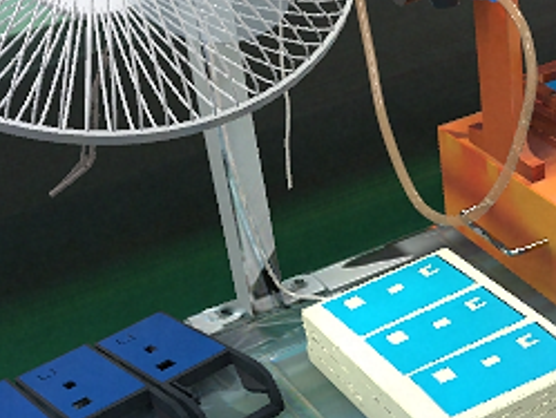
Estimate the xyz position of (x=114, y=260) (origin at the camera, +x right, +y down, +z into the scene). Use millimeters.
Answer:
(-171, 54, 1398)

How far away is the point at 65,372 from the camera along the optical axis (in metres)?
1.191

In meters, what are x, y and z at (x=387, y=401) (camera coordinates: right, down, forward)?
(0.088, 0.155, 1.041)

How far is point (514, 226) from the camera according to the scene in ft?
3.949

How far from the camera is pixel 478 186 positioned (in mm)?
1246

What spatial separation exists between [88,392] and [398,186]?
462mm

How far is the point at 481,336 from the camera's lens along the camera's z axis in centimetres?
107.7

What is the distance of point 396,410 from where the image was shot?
3.377 feet

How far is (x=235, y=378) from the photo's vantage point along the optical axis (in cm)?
117.7

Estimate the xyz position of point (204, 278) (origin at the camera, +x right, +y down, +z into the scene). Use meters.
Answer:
(-0.074, 0.071, 1.338)

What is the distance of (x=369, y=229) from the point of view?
137.4 centimetres

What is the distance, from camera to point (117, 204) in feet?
4.954

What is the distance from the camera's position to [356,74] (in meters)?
1.738

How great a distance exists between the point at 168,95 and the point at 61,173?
228 mm

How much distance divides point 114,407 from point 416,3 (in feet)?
3.340
